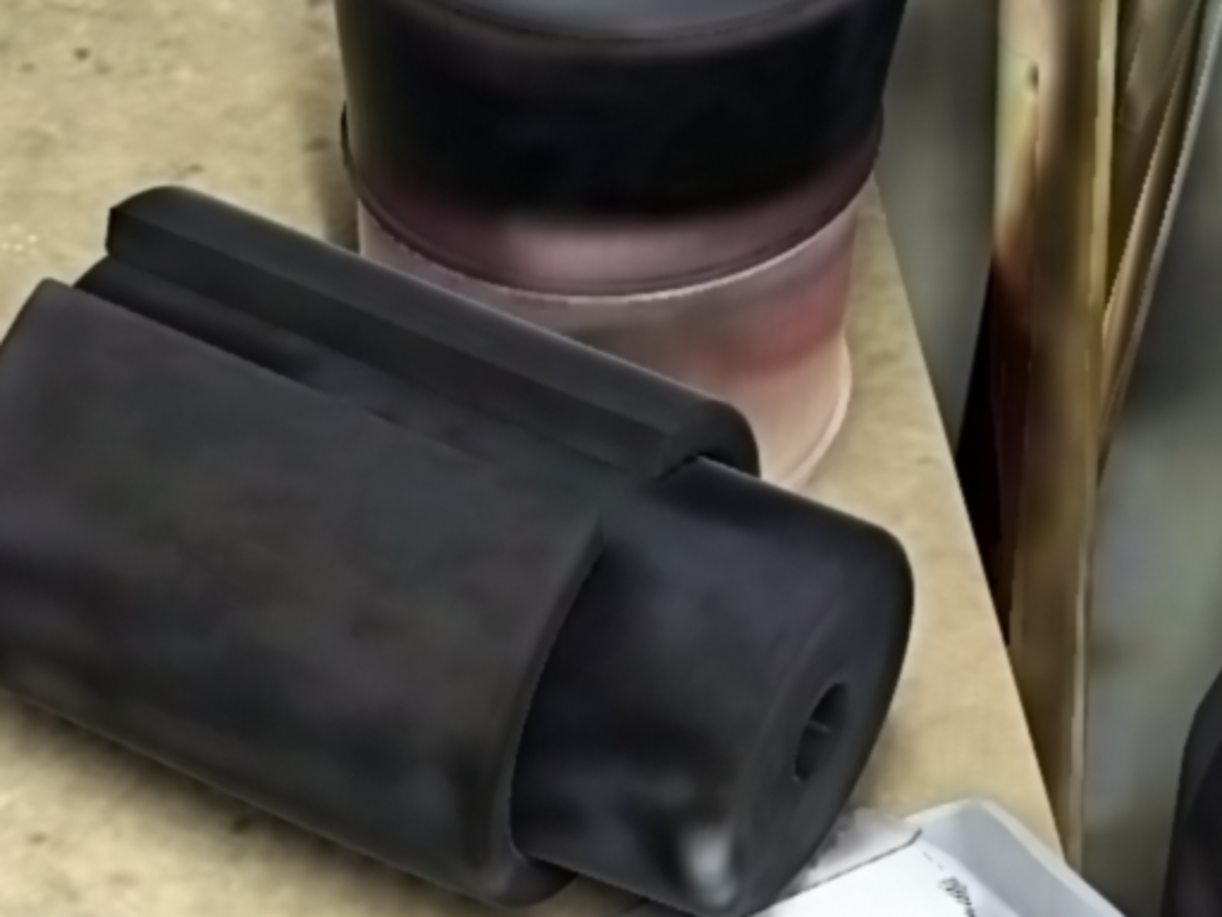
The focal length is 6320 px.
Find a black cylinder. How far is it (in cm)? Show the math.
Pixel: (590, 550)
Edge pixels: (320, 834), (524, 320)
Apparent span = √((524 - 320)² + (834 - 320)²) = 553 px
Physical span ≈ 9.4 cm
Distance from the camera = focal length × physical span / apparent span = 6320 × 9.4 / 553 = 107.4 cm
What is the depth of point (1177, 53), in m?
1.626
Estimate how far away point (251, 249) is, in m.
1.082
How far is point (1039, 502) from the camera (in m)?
1.594
